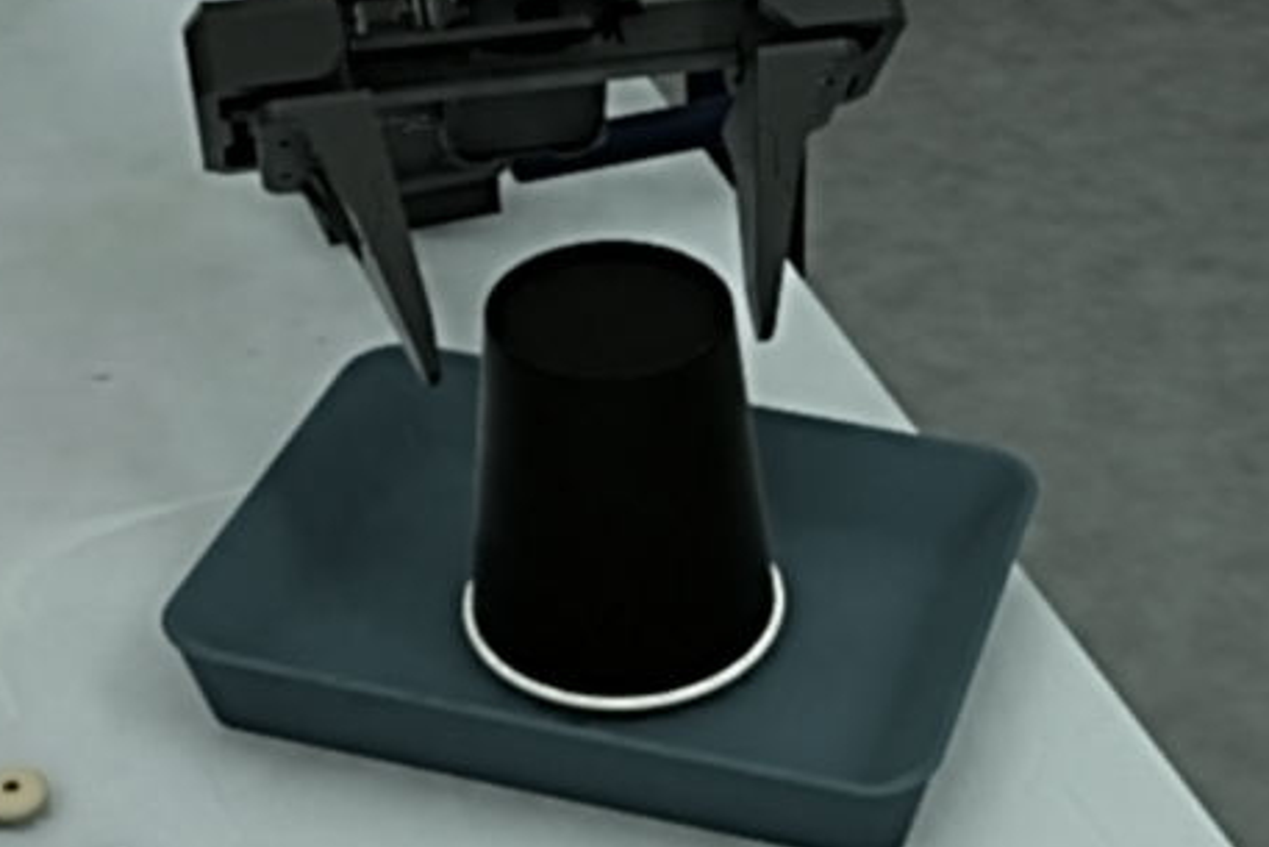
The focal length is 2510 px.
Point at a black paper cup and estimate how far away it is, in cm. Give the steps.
Location: (642, 404)
Edge pixels: (623, 239), (623, 710)
Span in pixels = 710 - 239 = 471 px
Physical span ≈ 12.4 cm
Distance from the camera = focal length × physical span / span in pixels = 2510 × 12.4 / 471 = 66.1 cm
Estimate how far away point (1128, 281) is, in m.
2.203
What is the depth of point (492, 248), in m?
0.863
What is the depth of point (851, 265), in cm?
221.2
